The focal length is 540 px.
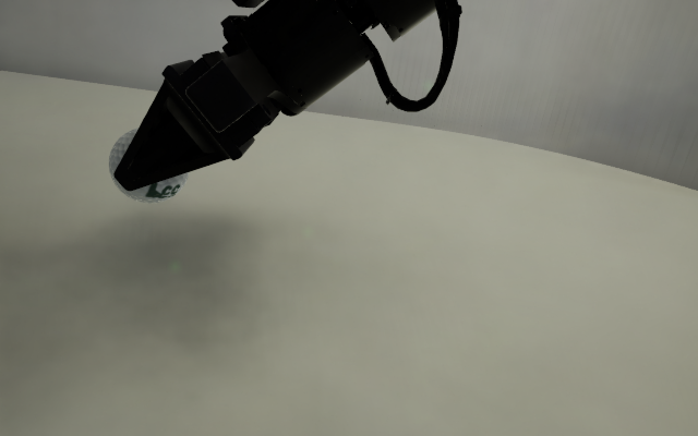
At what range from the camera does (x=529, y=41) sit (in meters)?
0.78

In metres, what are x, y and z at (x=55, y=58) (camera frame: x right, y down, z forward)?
(-0.409, -0.222, 0.749)

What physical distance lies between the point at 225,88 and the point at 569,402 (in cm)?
21.4

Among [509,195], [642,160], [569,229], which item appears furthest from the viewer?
[642,160]

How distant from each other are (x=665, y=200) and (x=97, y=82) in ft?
2.49

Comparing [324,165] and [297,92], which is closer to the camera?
[297,92]

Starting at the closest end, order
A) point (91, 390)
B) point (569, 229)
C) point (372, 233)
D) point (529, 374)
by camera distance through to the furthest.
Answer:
1. point (91, 390)
2. point (529, 374)
3. point (372, 233)
4. point (569, 229)

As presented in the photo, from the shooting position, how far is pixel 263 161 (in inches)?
20.99

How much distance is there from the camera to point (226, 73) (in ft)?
0.67

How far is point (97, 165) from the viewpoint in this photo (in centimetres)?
45.7

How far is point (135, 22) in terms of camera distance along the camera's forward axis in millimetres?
738

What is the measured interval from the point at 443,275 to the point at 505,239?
0.10m

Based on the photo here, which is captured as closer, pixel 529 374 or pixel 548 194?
pixel 529 374

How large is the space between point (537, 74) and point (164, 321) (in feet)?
2.28

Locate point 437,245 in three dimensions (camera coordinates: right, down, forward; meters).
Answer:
(0.067, 0.021, 0.408)

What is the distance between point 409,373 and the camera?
262mm

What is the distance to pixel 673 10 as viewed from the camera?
71.7cm

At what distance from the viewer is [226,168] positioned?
49.9 centimetres

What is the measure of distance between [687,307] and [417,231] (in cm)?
19.6

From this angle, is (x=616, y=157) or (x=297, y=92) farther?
(x=616, y=157)

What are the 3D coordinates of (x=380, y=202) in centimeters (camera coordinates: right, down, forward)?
(2.8, -1.4, 47.7)

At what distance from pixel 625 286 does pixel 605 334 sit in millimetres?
84

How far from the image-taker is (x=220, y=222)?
388 millimetres
